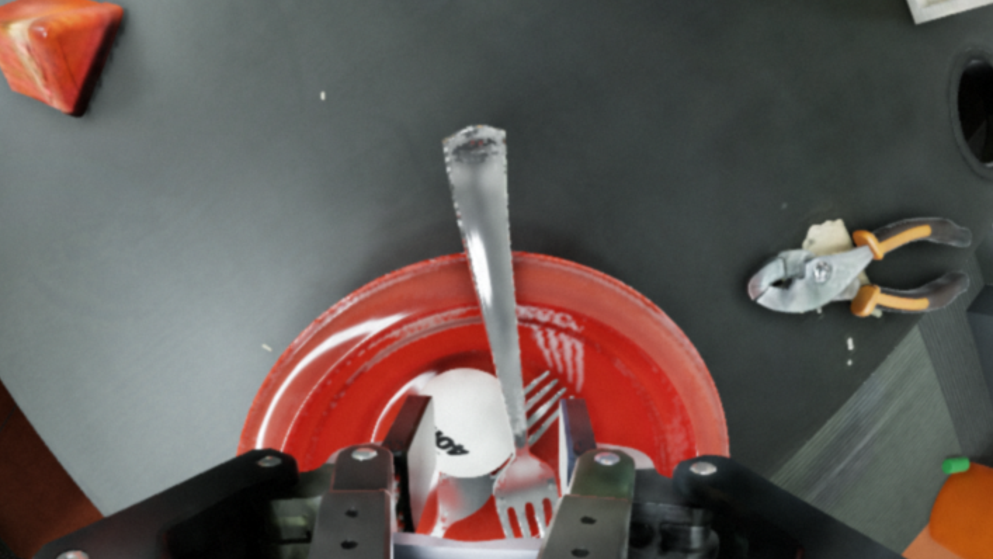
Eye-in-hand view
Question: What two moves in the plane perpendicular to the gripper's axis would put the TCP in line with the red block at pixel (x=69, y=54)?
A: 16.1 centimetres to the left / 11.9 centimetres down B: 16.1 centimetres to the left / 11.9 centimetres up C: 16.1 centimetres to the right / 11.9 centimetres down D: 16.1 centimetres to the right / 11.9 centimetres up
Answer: B

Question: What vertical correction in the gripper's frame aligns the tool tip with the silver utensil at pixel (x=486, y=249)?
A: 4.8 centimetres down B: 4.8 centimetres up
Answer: B

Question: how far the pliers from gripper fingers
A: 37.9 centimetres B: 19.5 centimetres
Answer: B

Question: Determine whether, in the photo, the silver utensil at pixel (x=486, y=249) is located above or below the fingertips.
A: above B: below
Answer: A

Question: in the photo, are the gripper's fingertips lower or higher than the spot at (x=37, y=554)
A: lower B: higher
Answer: B

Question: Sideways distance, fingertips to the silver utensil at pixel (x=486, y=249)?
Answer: 0.3 centimetres to the left

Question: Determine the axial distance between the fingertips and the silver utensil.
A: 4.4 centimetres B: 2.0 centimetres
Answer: B

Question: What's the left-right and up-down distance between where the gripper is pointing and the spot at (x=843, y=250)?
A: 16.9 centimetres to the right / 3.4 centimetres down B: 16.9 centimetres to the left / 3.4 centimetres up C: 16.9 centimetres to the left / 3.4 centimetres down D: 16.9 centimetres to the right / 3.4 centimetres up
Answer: D

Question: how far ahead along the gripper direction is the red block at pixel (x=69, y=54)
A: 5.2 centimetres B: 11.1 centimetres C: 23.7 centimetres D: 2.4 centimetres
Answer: D

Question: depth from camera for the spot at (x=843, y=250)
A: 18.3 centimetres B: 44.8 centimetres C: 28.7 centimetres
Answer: C

